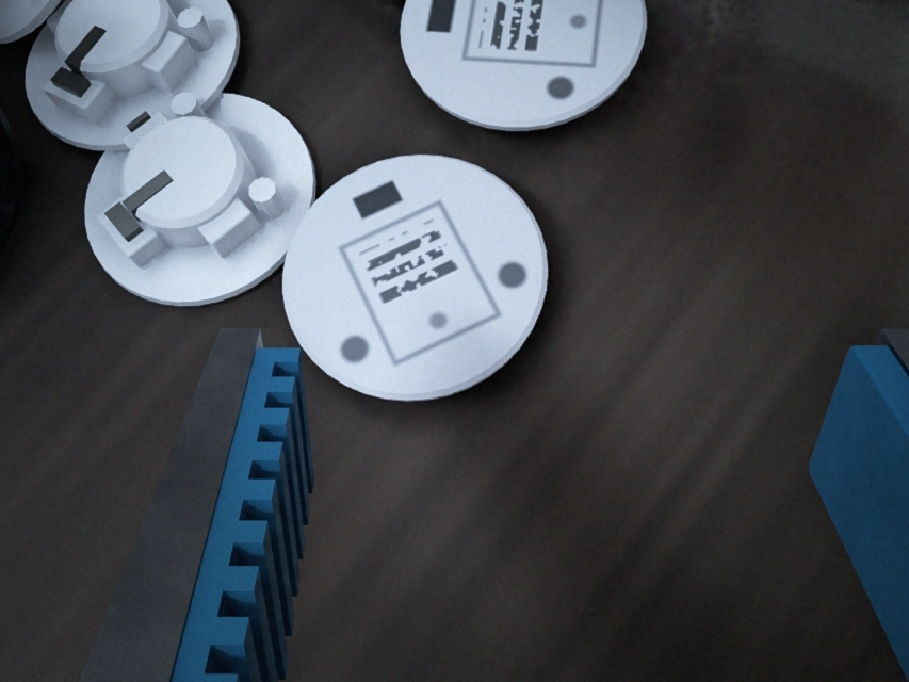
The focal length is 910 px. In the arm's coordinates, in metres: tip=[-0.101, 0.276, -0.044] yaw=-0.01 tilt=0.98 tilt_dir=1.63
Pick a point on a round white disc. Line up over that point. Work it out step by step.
Round white disc: pixel (408, 274)
Where the gripper would land: (555, 495)
Offset right in the picture ≈ -0.019 m
Offset up in the picture ≈ 0.031 m
Picture right, in the arm's axes = (cos(yaw), sin(yaw)) = (cos(-0.01), sin(-0.01)) = (1.000, -0.010)
Picture up, in the arm's axes = (-sin(yaw), cos(yaw)) = (0.010, 1.000)
Move = offset right · picture right + offset up · picture up = -0.019 · (1.000, -0.010) + 0.031 · (0.010, 1.000) = (-0.019, 0.031) m
New position = tip + move = (-0.101, 0.276) + (-0.019, 0.031) = (-0.120, 0.307) m
Distance to move = √((-0.019)² + 0.031²) = 0.036 m
Lined up already (within 0.02 m)? 0.036 ≥ 0.02, so no
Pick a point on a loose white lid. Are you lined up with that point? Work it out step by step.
Loose white lid: pixel (147, 229)
Where the gripper would land: (555, 495)
Offset right in the picture ≈ -0.061 m
Offset up in the picture ≈ 0.041 m
Picture right, in the arm's axes = (cos(yaw), sin(yaw)) = (cos(-0.01), sin(-0.01)) = (1.000, -0.010)
Picture up, in the arm's axes = (-sin(yaw), cos(yaw)) = (0.010, 1.000)
Move = offset right · picture right + offset up · picture up = -0.061 · (1.000, -0.010) + 0.041 · (0.010, 1.000) = (-0.061, 0.042) m
New position = tip + move = (-0.101, 0.276) + (-0.061, 0.042) = (-0.162, 0.318) m
Distance to move = √((-0.061)² + 0.042²) = 0.074 m
Lined up (within 0.02 m)? 0.074 ≥ 0.02, so no
